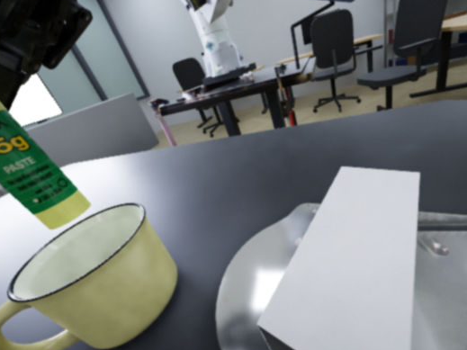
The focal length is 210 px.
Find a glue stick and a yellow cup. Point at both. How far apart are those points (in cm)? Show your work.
Glue stick: pixel (27, 182), depth ≈ 14.1 cm
Yellow cup: pixel (116, 291), depth ≈ 15.8 cm
Gap in the image plane ≈ 9.7 cm
Depth gap = 15.8 - 14.1 = 1.7 cm
Straight-line distance = √(gap in the image plane² + depth gap²) = √(9.7² + 1.7²) = 9.8 cm
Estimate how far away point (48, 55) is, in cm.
16.0
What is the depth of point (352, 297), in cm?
10.6
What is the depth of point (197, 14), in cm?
71.9
